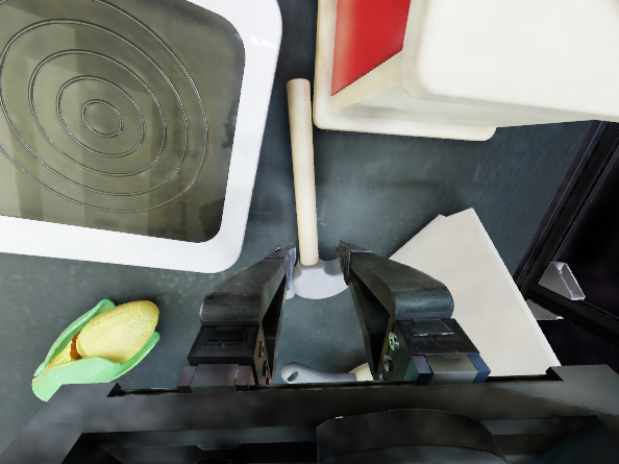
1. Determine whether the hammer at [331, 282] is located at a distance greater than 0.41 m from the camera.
no
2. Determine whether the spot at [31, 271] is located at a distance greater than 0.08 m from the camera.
yes
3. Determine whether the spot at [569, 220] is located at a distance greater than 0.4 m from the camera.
no
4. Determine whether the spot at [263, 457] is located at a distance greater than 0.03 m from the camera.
yes
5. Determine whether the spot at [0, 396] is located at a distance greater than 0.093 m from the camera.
yes
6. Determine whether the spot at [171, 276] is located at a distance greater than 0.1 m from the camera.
yes
